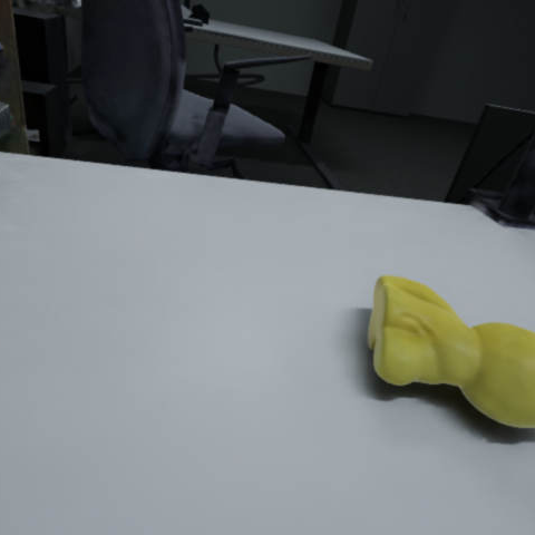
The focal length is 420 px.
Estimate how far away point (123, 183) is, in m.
0.33
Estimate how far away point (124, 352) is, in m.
0.18
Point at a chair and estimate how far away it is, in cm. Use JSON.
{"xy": [113, 52], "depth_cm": 112.9}
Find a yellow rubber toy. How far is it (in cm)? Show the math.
Pixel: (434, 353)
Opposite edges: (468, 401), (496, 322)
Apparent span = √((496 - 468)² + (401 - 322)²) = 84 px
Actual span ≈ 3.6 cm
Distance = focal length · actual span / apparent span = 420 · 3.6 / 84 = 18.0 cm
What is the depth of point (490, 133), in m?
1.28
